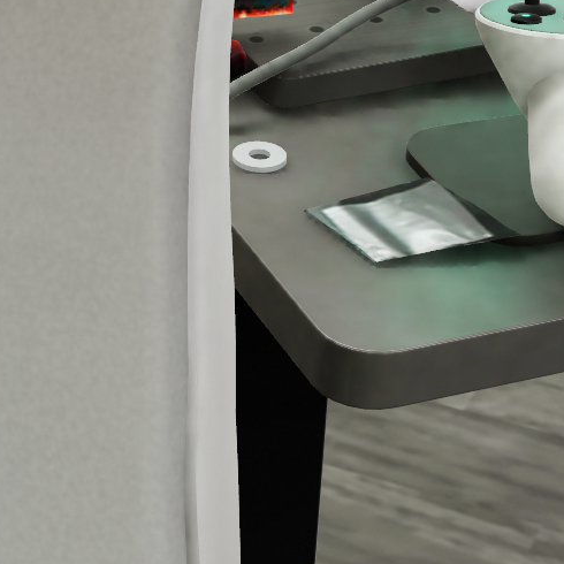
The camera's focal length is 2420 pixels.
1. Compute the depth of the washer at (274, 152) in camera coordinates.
85.2 cm.
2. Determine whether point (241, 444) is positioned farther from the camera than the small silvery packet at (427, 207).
Yes.
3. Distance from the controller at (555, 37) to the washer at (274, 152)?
13.4 cm.
